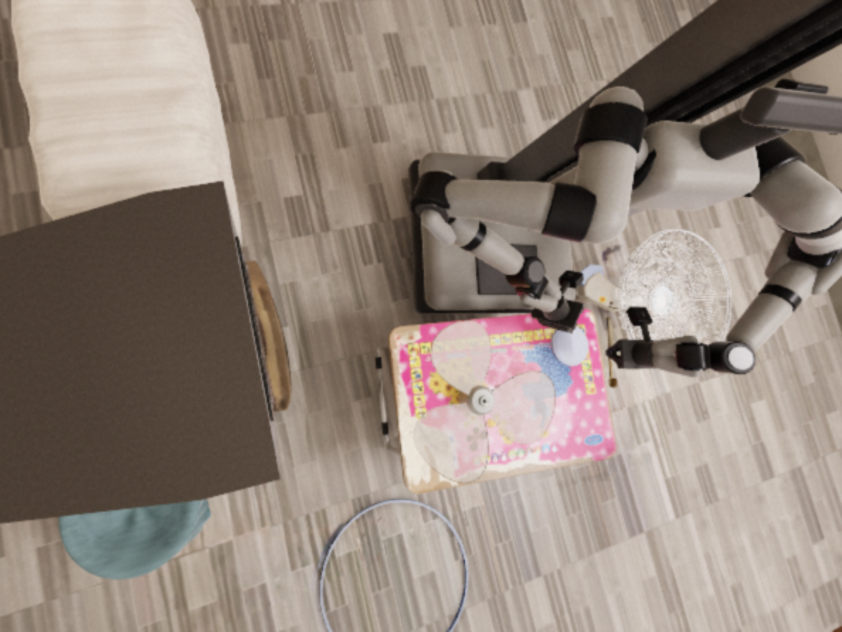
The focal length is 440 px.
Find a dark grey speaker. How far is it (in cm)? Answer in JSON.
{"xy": [116, 364], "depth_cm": 56.3}
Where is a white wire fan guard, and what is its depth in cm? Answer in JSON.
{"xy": [654, 308], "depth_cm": 140.1}
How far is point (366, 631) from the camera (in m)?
1.244
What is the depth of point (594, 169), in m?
0.678
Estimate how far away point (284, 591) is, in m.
1.216
